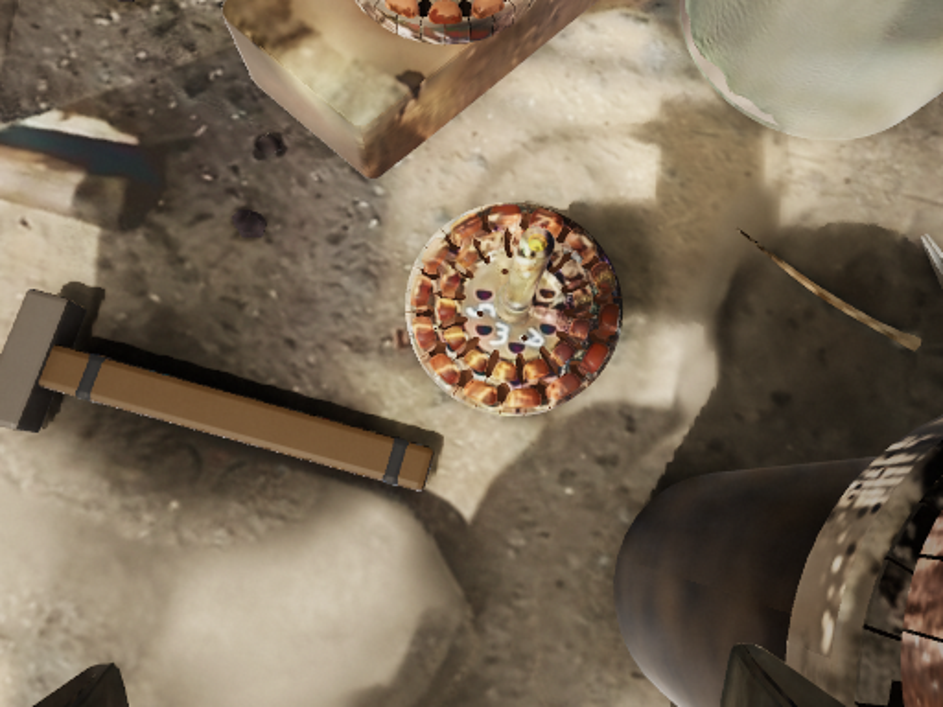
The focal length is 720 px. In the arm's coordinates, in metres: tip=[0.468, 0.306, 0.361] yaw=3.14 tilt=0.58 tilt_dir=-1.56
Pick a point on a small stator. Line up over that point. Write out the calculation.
Small stator: at (476, 321)
Where the gripper would land: (438, 543)
Offset right in the image: about 0.025 m
Offset up in the image: about 0.131 m
Image right, in the arm's axes = (cos(yaw), sin(yaw)) = (cos(3.14), sin(3.14)) = (-1.000, 0.002)
Image up, in the arm's axes = (-sin(yaw), cos(yaw)) = (-0.002, -1.000)
Move = offset right * image right + offset up * image up = 0.025 * (-1.000, 0.002) + 0.131 * (-0.002, -1.000) = (-0.025, -0.131) m
Goal = tip + move = (0.468, 0.306) + (-0.025, -0.131) = (0.443, 0.175) m
Length of the move = sqrt((-0.025)^2 + (-0.131)^2) = 0.133 m
Lined up to begin with (within 0.02 m)? 0.133 >= 0.02, so no
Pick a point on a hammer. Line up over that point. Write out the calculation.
Hammer: at (269, 426)
Where the gripper would land: (438, 543)
Offset right in the image: about -0.095 m
Offset up in the image: about 0.069 m
Image right, in the arm's axes = (cos(yaw), sin(yaw)) = (cos(3.14), sin(3.14)) = (-1.000, 0.002)
Image up, in the arm's axes = (-sin(yaw), cos(yaw)) = (-0.002, -1.000)
Move = offset right * image right + offset up * image up = -0.095 * (-1.000, 0.002) + 0.069 * (-0.002, -1.000) = (0.095, -0.069) m
Goal = tip + move = (0.468, 0.306) + (0.095, -0.069) = (0.563, 0.237) m
Length of the move = sqrt(0.095^2 + (-0.069)^2) = 0.117 m
Lined up to begin with (within 0.02 m)? 0.117 >= 0.02, so no
